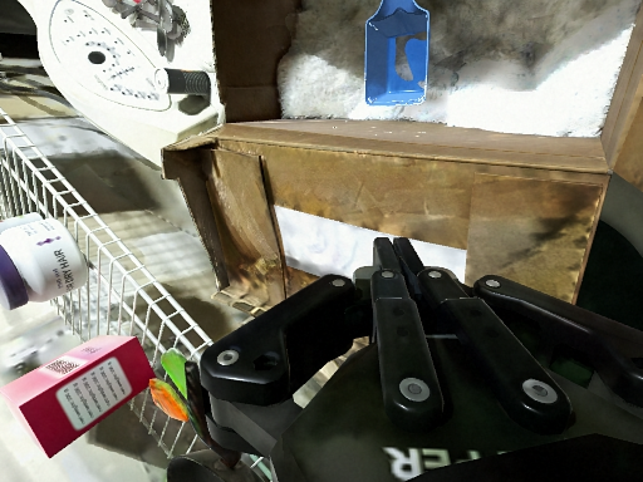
nearer to lens (the pink sweetener box at [94, 370] / the blue scoop at [393, 19]): The blue scoop.
closer to viewer the orange spatula at [168, 398] vs the spot at [361, 149]: The spot at [361, 149].
nearer of the white jar at [44, 241] and the spot at [67, 93]: The white jar at [44, 241].
the spot at [402, 466] depth from viewpoint: 6.4 cm.
